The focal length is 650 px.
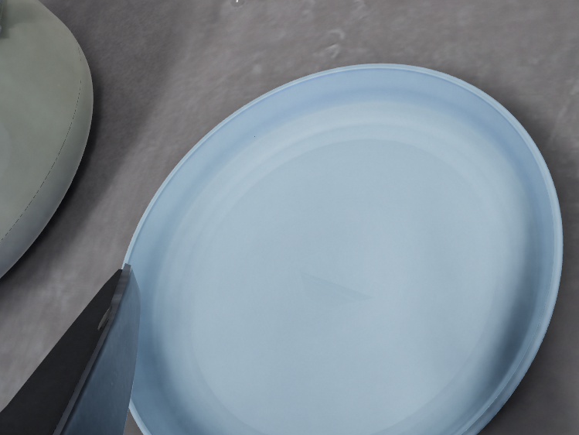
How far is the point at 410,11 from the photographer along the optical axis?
13.81 inches

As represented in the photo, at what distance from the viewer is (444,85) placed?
28.4cm

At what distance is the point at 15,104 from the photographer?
34.2 cm

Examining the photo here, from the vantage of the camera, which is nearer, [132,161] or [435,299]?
[435,299]

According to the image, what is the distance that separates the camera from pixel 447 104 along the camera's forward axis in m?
0.29

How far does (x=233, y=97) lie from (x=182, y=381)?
0.554 feet

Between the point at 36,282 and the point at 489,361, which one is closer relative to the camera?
the point at 489,361

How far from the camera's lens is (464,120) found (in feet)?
0.93

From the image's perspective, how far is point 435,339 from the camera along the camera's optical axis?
0.25 meters

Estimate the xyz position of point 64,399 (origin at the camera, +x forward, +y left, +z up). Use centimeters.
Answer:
(9.8, 3.4, -2.7)

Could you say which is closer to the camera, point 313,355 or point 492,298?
point 492,298

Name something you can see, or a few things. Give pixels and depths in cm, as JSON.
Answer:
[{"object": "blue plate", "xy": [396, 207], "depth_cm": 28.8}]

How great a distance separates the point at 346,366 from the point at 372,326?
0.063ft

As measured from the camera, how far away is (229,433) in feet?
0.88

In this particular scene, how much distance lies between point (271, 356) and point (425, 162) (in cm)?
11.0

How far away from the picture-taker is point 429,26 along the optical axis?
33.9 centimetres

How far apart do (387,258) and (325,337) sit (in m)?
0.04

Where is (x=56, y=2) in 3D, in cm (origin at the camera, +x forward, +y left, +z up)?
(53.6, 19.0, 17.5)
